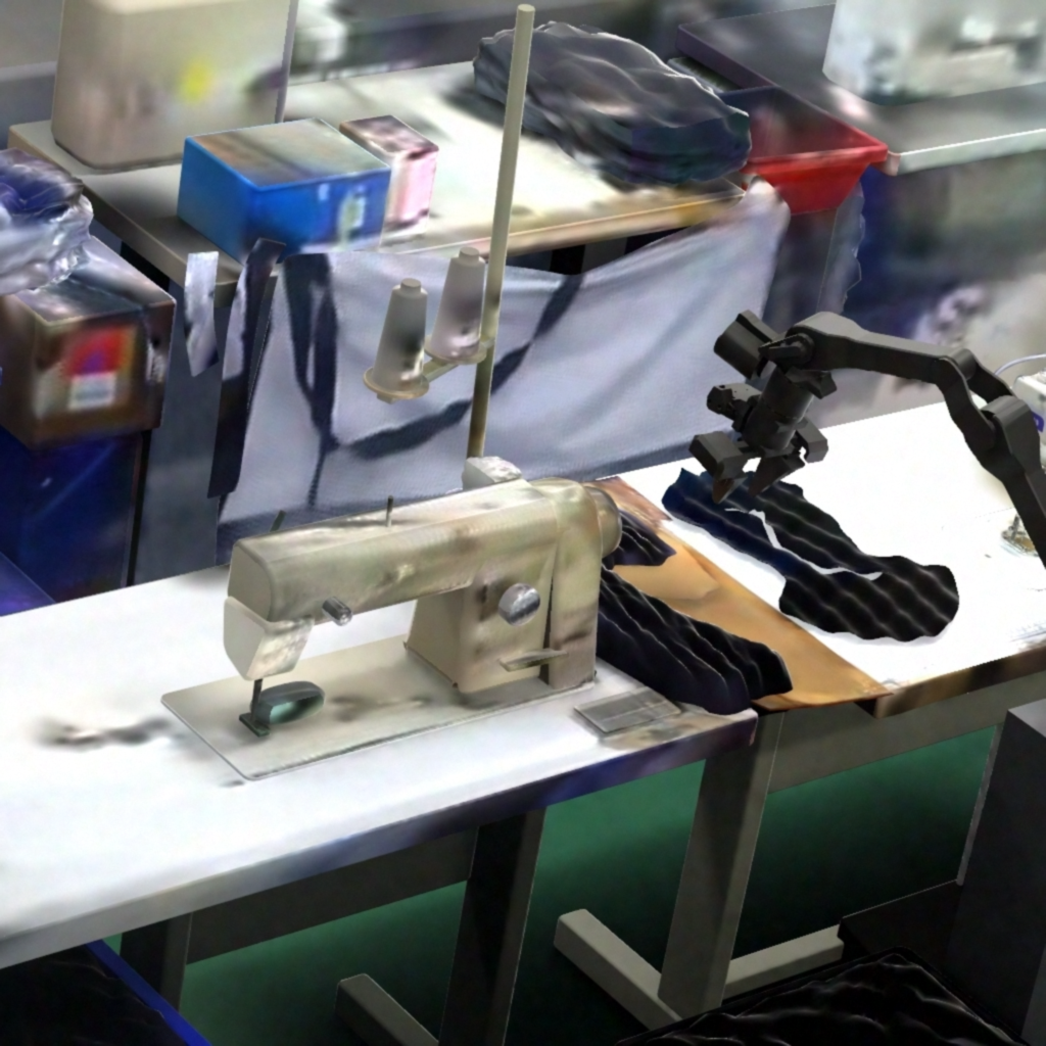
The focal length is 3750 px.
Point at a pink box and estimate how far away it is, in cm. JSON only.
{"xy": [421, 160], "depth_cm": 523.1}
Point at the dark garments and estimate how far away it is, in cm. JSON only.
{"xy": [630, 134], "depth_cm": 555.0}
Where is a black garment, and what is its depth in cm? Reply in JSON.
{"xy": [910, 591], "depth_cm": 456.3}
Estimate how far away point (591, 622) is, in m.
4.236
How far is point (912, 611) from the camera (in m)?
4.532
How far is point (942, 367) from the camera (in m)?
4.306
